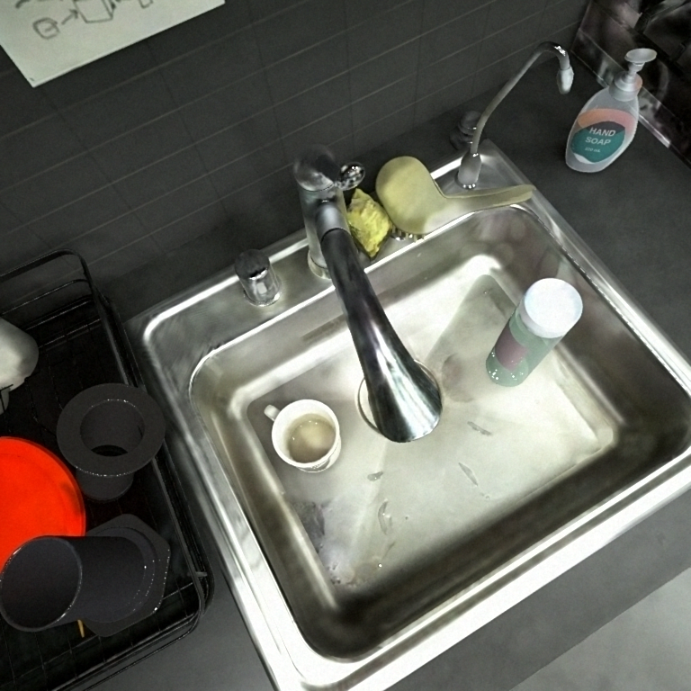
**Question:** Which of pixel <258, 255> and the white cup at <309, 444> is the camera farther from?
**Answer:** As for pixel <258, 255> and the white cup at <309, 444>, the farther away is the white cup at <309, 444>.

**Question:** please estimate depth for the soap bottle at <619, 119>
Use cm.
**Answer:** The soap bottle at <619, 119> is at a depth of 58.6 centimeters.

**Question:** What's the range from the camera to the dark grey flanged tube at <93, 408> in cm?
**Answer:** Measured from the camera, the dark grey flanged tube at <93, 408> is 42.8 centimeters away.

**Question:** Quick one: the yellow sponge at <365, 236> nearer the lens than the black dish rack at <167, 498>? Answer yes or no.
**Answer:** no

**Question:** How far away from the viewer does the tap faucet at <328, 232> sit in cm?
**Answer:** The depth of the tap faucet at <328, 232> is 44.5 centimeters.

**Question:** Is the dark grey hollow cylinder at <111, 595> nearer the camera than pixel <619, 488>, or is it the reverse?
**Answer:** Checking the dark grey hollow cylinder at <111, 595> against pixel <619, 488>, the one with less depth is the dark grey hollow cylinder at <111, 595>.

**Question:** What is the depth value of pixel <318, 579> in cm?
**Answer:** From the lens, pixel <318, 579> is about 62.8 centimeters away.

